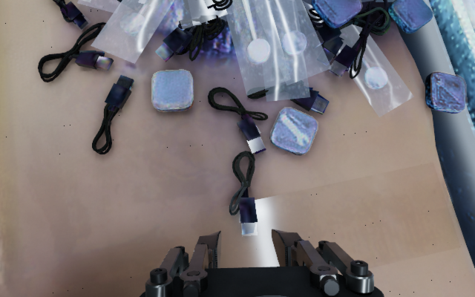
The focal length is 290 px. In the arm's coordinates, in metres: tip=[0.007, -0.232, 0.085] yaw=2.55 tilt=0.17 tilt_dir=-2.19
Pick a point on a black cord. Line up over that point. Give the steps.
Black cord: pixel (250, 223)
Going straight down, the gripper lands at: (244, 230)
Error right in the picture ~ 0.005 m
Error up in the picture ~ 0.005 m
Picture right, in the arm's axes = (cos(yaw), sin(yaw)) = (cos(2.55), sin(2.55)) = (-0.830, 0.558)
Picture up, in the arm's axes = (-sin(yaw), cos(yaw)) = (-0.558, -0.830)
Move = error right * picture right + error up * picture up = 0.005 * (-0.830, 0.558) + 0.005 * (-0.558, -0.830) = (-0.007, -0.001) m
Target = tip + move = (0.007, -0.232) + (-0.007, -0.001) = (0.000, -0.233) m
Distance to move = sqrt((-0.007)**2 + (-0.001)**2) = 0.007 m
Lined up before moving (within 0.02 m)? 0.007 < 0.02, so yes
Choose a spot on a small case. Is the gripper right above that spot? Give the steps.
Small case: pixel (300, 136)
Going straight down, the gripper lands at: (244, 230)
Error right in the picture ~ 0.055 m
Error up in the picture ~ 0.083 m
Picture right, in the arm's axes = (cos(yaw), sin(yaw)) = (cos(2.55), sin(2.55)) = (-0.830, 0.558)
Picture up, in the arm's axes = (-sin(yaw), cos(yaw)) = (-0.558, -0.830)
Move = error right * picture right + error up * picture up = 0.055 * (-0.830, 0.558) + 0.083 * (-0.558, -0.830) = (-0.092, -0.038) m
Target = tip + move = (0.007, -0.232) + (-0.092, -0.038) = (-0.085, -0.270) m
Distance to move = sqrt((-0.092)**2 + (-0.038)**2) = 0.100 m
Lined up (within 0.02 m)? 0.100 >= 0.02, so no
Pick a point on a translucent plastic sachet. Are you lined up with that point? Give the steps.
Translucent plastic sachet: pixel (128, 43)
Going straight down, the gripper lands at: (244, 230)
Error right in the picture ~ -0.094 m
Error up in the picture ~ 0.161 m
Picture right, in the arm's axes = (cos(yaw), sin(yaw)) = (cos(2.55), sin(2.55)) = (-0.830, 0.558)
Picture up, in the arm's axes = (-sin(yaw), cos(yaw)) = (-0.558, -0.830)
Move = error right * picture right + error up * picture up = -0.094 * (-0.830, 0.558) + 0.161 * (-0.558, -0.830) = (-0.012, -0.186) m
Target = tip + move = (0.007, -0.232) + (-0.012, -0.186) = (-0.005, -0.418) m
Distance to move = sqrt((-0.012)**2 + (-0.186)**2) = 0.186 m
Lined up (within 0.02 m)? 0.186 >= 0.02, so no
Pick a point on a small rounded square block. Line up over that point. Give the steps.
Small rounded square block: pixel (455, 99)
Going straight down, the gripper lands at: (244, 230)
Error right in the picture ~ 0.211 m
Error up in the picture ~ 0.114 m
Picture right, in the arm's axes = (cos(yaw), sin(yaw)) = (cos(2.55), sin(2.55)) = (-0.830, 0.558)
Picture up, in the arm's axes = (-sin(yaw), cos(yaw)) = (-0.558, -0.830)
Move = error right * picture right + error up * picture up = 0.211 * (-0.830, 0.558) + 0.114 * (-0.558, -0.830) = (-0.239, 0.023) m
Target = tip + move = (0.007, -0.232) + (-0.239, 0.023) = (-0.232, -0.209) m
Distance to move = sqrt((-0.239)**2 + 0.023**2) = 0.240 m
Lined up before moving (within 0.02 m)? 0.240 >= 0.02, so no
